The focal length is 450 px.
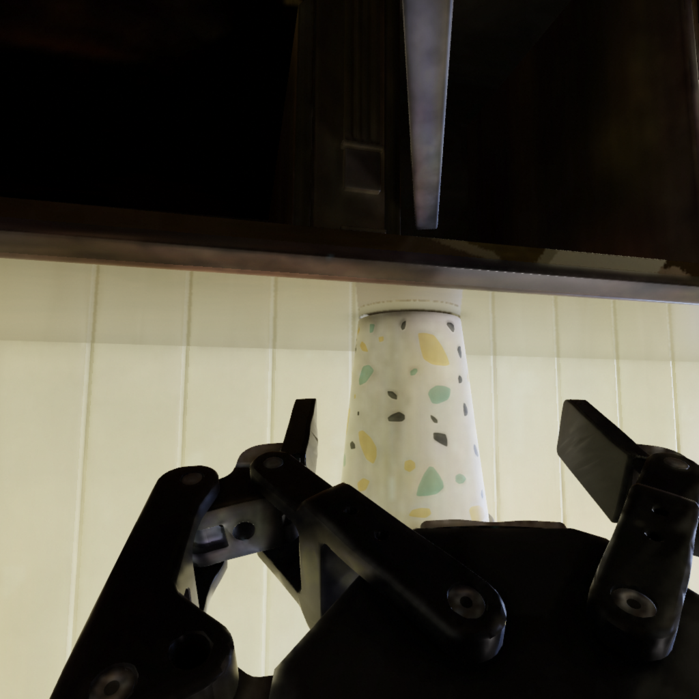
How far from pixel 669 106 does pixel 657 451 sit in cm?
22.5

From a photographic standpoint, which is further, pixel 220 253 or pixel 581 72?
pixel 581 72

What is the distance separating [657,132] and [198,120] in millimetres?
267

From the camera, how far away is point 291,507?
0.095 m

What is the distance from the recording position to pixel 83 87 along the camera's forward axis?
9.49 inches

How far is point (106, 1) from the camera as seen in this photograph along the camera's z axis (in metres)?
0.188

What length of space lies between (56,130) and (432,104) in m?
0.276

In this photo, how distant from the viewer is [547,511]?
508mm

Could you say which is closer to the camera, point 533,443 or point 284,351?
point 284,351

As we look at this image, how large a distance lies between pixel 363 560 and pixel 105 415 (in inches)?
16.10

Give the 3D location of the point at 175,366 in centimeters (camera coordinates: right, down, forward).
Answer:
(-16.8, 1.6, 43.3)

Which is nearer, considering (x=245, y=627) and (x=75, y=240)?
(x=75, y=240)

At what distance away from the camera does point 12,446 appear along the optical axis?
1.301ft

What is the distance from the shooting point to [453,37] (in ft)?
1.193

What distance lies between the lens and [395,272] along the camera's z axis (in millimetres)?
177

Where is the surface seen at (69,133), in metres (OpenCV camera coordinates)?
(-0.176, -0.136, 0.283)

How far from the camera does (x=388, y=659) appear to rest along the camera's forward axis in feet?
0.219

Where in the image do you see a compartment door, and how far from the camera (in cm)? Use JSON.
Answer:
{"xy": [428, 119], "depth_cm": 11.6}
